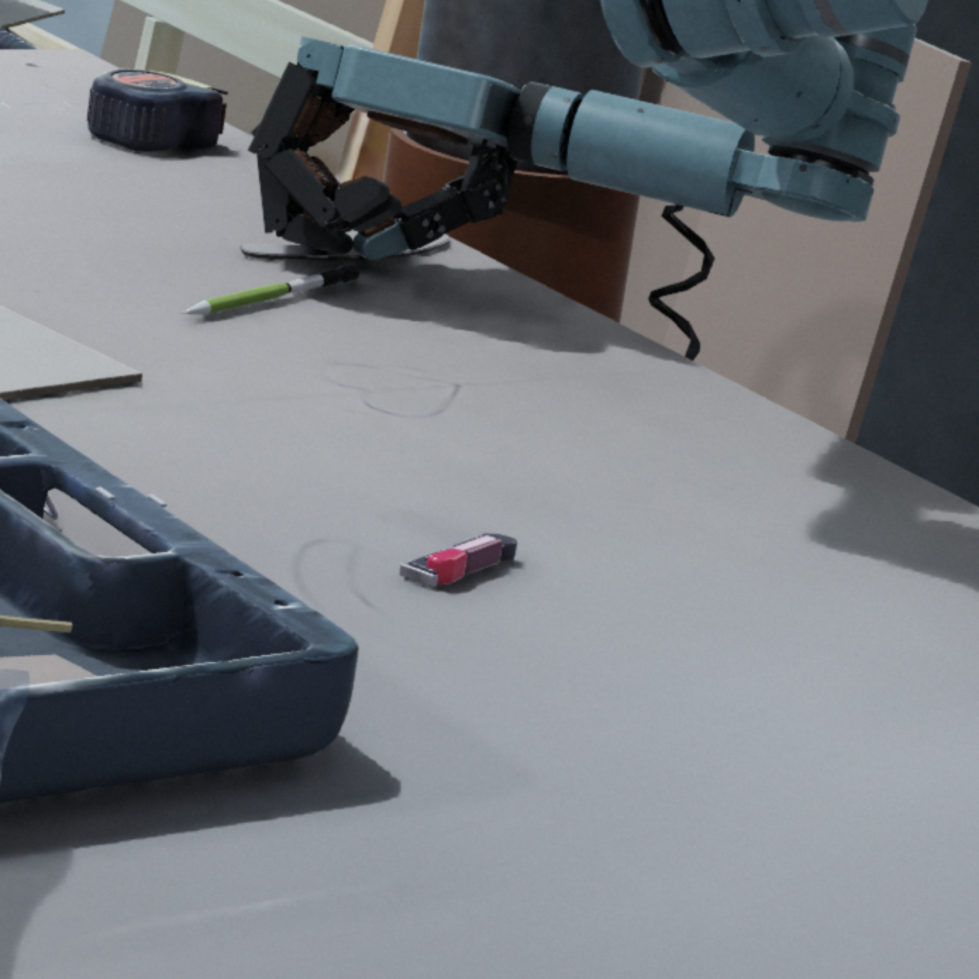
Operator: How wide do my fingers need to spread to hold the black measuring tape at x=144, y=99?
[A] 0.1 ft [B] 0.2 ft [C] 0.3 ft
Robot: [C] 0.3 ft
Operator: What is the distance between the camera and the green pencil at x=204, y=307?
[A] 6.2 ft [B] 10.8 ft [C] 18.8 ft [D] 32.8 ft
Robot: [A] 6.2 ft
